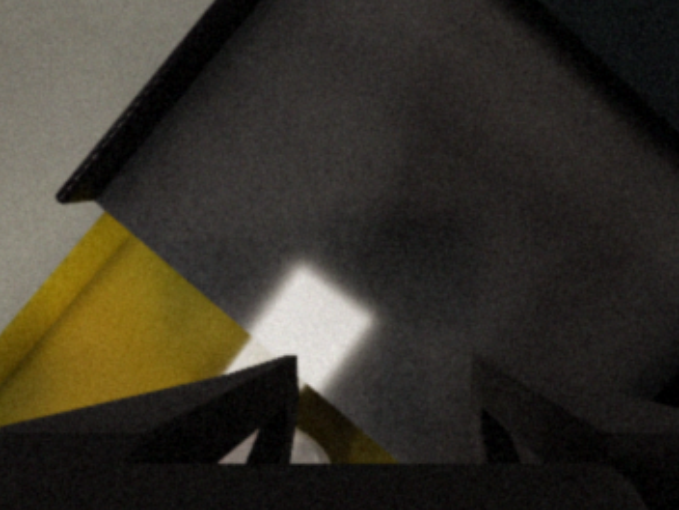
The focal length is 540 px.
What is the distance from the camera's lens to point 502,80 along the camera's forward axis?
17.0 cm

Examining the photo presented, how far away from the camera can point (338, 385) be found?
19.5 centimetres

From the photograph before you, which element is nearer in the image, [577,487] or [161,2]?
[577,487]

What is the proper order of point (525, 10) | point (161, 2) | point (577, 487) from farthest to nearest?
point (161, 2) → point (525, 10) → point (577, 487)

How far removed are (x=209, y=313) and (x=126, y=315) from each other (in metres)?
0.038

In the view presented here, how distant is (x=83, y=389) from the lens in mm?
265

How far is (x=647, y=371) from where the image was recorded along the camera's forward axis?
0.594 feet

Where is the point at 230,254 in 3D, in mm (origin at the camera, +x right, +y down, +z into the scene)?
(-37, -1, 191)

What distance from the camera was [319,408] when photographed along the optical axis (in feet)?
0.832

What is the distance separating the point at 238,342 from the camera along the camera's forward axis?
0.252m

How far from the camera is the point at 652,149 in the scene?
168 millimetres

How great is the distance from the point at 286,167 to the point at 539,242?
0.090m

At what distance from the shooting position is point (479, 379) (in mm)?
120

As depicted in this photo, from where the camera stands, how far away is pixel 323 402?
253mm

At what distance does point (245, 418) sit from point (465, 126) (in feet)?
0.396

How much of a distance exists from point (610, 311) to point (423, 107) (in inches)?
3.75

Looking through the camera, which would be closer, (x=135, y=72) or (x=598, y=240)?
(x=598, y=240)

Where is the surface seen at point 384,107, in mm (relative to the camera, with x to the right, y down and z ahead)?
(15, -49, 176)

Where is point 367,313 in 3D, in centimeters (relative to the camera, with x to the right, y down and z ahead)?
(1.0, 2.0, 18.9)

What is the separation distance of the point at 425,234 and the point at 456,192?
1.8 centimetres

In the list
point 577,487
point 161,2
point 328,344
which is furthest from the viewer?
point 161,2

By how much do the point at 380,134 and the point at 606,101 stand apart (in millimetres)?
76

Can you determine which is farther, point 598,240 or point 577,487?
point 598,240
